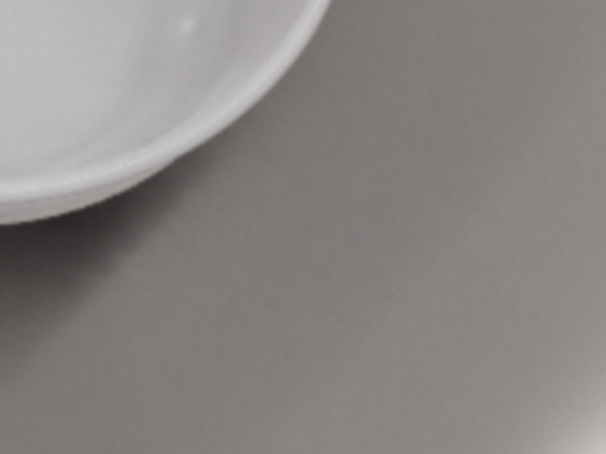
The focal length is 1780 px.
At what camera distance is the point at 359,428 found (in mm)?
339

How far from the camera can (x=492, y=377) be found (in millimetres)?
347

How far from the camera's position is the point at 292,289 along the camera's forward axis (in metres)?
0.35

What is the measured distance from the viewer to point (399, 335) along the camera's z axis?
347 mm

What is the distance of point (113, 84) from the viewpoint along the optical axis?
13.43 inches

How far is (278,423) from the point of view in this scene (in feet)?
1.10

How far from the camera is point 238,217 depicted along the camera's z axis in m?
0.35
